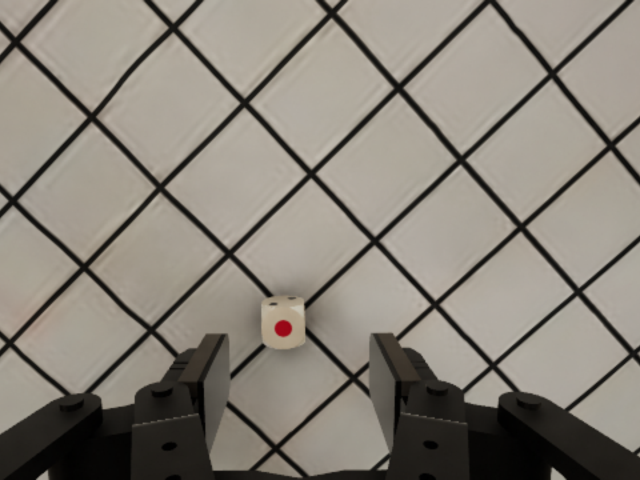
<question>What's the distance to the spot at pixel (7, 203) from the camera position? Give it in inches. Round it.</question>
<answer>It's 7 in away.</answer>
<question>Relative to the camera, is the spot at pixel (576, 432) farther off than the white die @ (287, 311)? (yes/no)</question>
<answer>No</answer>
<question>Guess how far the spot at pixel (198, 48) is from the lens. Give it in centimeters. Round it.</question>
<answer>I'd estimate 17 cm.</answer>
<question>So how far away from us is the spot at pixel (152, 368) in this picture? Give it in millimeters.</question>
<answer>Close to 195 mm.</answer>
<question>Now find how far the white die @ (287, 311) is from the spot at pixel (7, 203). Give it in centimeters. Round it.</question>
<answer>They're about 12 cm apart.</answer>
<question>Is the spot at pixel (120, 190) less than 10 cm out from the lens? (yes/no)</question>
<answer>No</answer>
